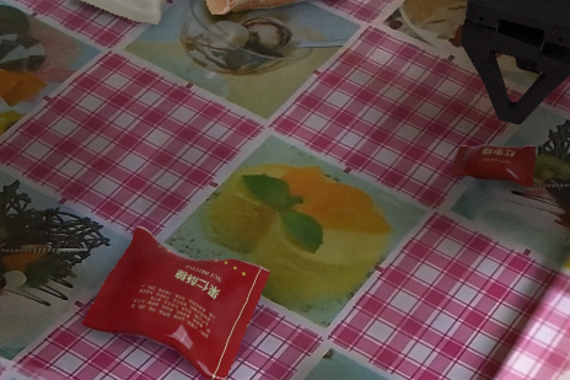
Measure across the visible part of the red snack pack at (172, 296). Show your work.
Actual span: about 8.5 cm
Endpoints: (111, 270), (246, 327)
Span in pixels = sqrt((246 - 111)^2 + (327 - 270)^2) = 147 px
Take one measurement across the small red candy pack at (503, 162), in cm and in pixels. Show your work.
Actual span: about 5.1 cm
Endpoints: (456, 156), (534, 166)
Span in pixels = sqrt((534 - 456)^2 + (166 - 156)^2) = 79 px
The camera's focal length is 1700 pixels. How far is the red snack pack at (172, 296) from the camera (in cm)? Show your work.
Distance from the camera = focal length * actual span / span in pixels = 1700 * 8.5 / 147 = 98.3 cm
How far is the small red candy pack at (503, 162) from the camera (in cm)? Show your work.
Distance from the camera = focal length * actual span / span in pixels = 1700 * 5.1 / 79 = 109.7 cm
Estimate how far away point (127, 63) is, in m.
1.13
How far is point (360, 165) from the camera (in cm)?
107.7
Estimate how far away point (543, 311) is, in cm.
100.1
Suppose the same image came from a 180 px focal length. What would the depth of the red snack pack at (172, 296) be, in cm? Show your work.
Distance from the camera = focal length * actual span / span in pixels = 180 * 8.5 / 147 = 10.4 cm
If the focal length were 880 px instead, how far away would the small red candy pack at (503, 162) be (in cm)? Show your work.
Distance from the camera = focal length * actual span / span in pixels = 880 * 5.1 / 79 = 56.8 cm
